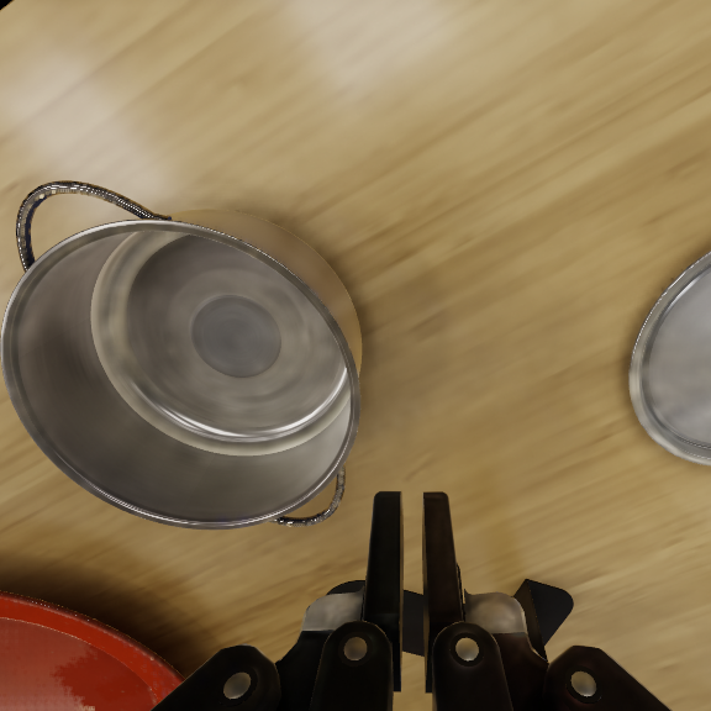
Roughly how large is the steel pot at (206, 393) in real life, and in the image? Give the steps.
Physical span ≈ 12.2 cm
Edges: (149, 520), (209, 208)
Apparent span = √((209 − 149)² + (520 − 208)²) = 318 px
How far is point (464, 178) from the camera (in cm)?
19.5
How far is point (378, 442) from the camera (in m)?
0.246
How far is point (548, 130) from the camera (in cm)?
18.8
